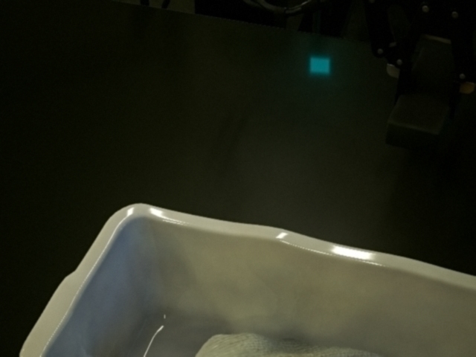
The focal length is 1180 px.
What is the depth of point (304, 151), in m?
1.113
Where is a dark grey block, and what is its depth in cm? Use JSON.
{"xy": [412, 122], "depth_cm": 102.6}
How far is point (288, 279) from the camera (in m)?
0.897
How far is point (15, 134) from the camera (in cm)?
113.4
